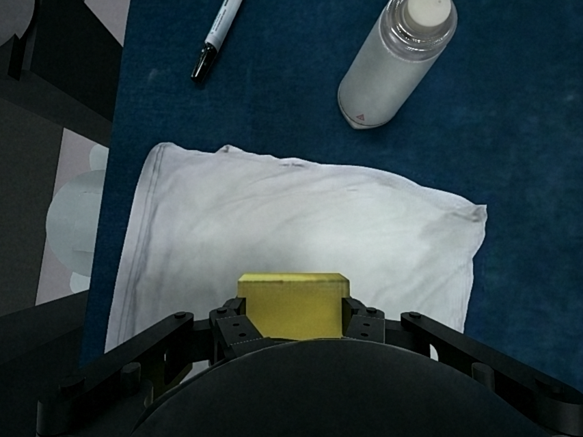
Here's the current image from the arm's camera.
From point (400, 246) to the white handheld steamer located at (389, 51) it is 19 centimeters.
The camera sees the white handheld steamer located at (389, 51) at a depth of 18 centimeters.
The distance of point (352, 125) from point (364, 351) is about 27 centimeters.
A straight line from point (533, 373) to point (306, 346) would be 8 centimeters long.
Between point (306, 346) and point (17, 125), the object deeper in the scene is point (17, 125).
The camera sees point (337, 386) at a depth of 2 centimeters.
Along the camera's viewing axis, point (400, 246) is 26 centimeters out.
